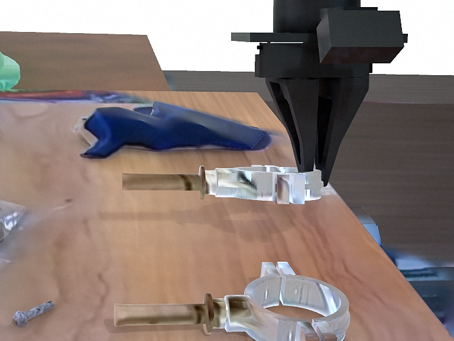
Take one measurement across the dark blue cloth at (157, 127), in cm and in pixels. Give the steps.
True size ≈ 15.1 cm
Opposite edges: (80, 132), (239, 123)
Apparent size = √((239 − 80)² + (132 − 123)²) = 159 px
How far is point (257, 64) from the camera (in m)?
0.596
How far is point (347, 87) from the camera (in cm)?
59.8
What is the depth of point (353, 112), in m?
0.608
